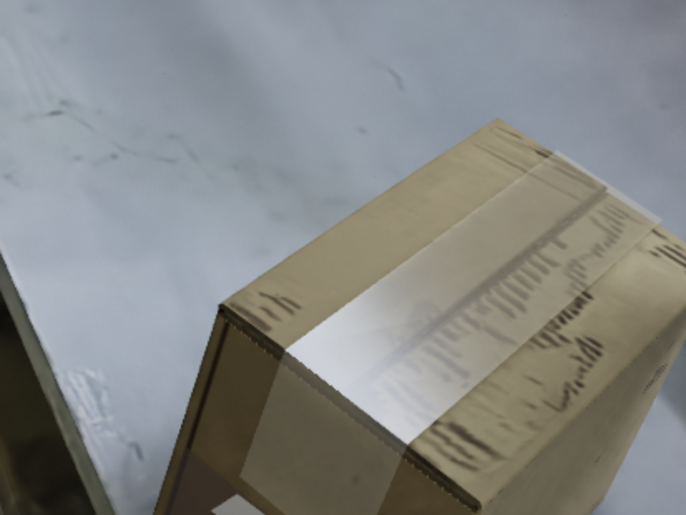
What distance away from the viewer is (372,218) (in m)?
0.642

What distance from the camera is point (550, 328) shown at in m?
0.619

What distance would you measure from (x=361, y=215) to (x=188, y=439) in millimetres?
104

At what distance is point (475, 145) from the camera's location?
69.9cm

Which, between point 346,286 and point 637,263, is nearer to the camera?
point 346,286

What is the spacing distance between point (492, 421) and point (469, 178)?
13.7cm

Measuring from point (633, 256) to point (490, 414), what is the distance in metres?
0.125

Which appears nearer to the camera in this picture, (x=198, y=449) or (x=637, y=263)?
(x=198, y=449)

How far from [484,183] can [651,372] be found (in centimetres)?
9.7

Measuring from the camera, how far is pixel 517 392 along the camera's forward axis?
58.6cm

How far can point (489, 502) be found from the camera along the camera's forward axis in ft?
1.786

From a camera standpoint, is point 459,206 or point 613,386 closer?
point 613,386

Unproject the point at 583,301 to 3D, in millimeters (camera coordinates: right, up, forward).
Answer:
(88, -16, 637)

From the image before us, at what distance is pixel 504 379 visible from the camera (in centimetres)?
59.0

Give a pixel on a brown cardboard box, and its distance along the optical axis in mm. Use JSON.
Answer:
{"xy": [563, 436], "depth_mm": 588}

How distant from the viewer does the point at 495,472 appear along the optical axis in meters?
0.552

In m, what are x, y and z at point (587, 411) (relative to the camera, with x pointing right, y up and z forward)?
(0.083, -0.052, 0.598)

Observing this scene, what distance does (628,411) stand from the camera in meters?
0.680
